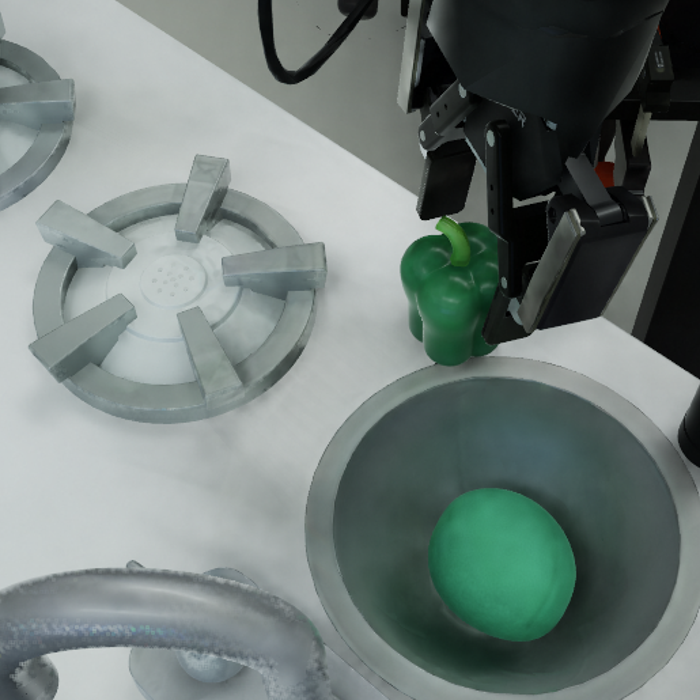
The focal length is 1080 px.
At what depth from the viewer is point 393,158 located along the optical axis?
1790mm

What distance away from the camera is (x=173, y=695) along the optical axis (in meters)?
0.392

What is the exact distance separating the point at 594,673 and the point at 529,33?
254 mm

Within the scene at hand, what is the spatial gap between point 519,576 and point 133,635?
21.6 cm

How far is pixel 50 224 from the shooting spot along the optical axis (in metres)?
0.502

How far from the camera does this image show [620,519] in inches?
19.01

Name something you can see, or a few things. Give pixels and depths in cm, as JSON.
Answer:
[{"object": "tap spout", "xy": [284, 658], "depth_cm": 27.8}]

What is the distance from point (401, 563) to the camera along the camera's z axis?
0.495 meters

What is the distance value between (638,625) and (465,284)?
159 millimetres

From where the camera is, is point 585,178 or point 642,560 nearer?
point 585,178

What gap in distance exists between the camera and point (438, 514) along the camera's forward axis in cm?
51.0

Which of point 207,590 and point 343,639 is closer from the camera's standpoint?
point 207,590

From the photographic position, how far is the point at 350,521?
0.472 metres

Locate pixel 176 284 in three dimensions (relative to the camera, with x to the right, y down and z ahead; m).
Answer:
(-0.079, -0.030, 0.491)

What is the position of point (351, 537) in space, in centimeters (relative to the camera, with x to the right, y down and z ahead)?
(0.1, 8.3, 47.1)

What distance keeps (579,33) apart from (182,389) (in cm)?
23.0

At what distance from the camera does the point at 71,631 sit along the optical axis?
10.19 inches

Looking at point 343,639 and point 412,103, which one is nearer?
point 343,639
